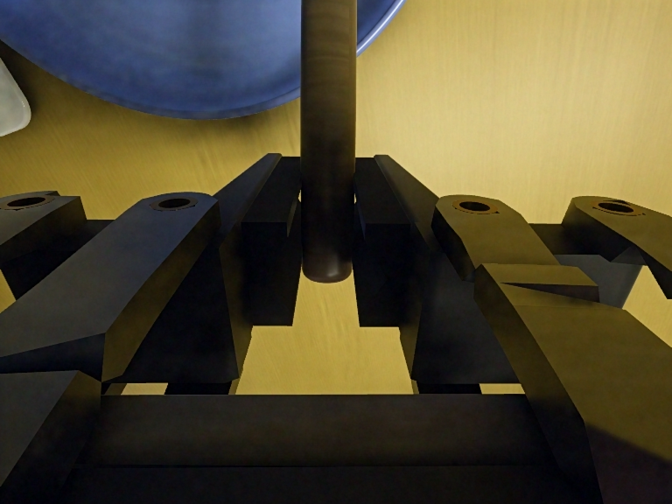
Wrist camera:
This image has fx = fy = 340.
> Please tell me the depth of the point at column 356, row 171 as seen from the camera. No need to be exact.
3 in.
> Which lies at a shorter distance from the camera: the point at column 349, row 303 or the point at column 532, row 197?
The point at column 532, row 197.
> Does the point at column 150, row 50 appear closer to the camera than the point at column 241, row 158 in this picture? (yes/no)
Yes.
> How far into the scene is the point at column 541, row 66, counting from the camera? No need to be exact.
7 in.
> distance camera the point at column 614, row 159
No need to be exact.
7 in.
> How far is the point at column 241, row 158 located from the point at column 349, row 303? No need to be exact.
5 in.
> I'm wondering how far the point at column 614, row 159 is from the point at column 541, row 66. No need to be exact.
3 in.
